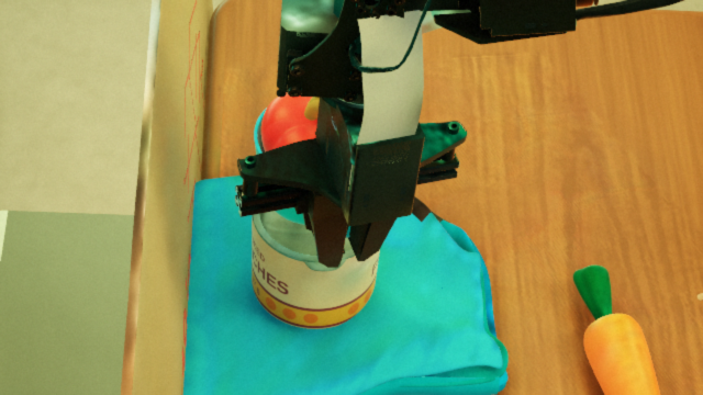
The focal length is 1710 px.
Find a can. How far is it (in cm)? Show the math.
Pixel: (299, 304)
Endpoints: (251, 266), (370, 296)
Apparent size = √((370 - 251)² + (296 - 266)²) = 123 px
True size ≈ 6.0 cm
Distance = focal length · true size / apparent size = 1710 · 6.0 / 123 = 83.4 cm
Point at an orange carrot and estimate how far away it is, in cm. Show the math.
Pixel: (622, 362)
Endpoints: (584, 343), (639, 325)
Apparent size = √((639 - 584)² + (343 - 325)²) = 58 px
True size ≈ 2.8 cm
Distance = focal length · true size / apparent size = 1710 · 2.8 / 58 = 82.6 cm
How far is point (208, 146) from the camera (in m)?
0.929
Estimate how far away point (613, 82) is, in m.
0.984
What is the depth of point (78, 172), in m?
1.838
